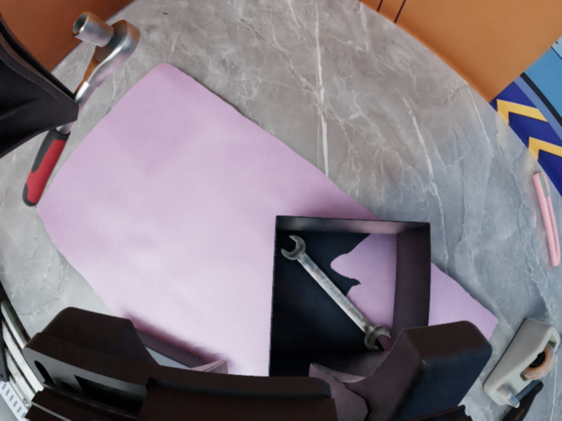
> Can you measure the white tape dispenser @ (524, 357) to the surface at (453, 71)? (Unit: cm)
approx. 40.9 cm
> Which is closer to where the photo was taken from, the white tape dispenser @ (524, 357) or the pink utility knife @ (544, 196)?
the white tape dispenser
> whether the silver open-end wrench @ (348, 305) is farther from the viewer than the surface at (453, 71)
no
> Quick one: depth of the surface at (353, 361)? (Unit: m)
approx. 0.224 m
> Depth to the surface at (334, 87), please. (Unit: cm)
approx. 31.2 cm
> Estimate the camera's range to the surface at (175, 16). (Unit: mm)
approx. 337 mm
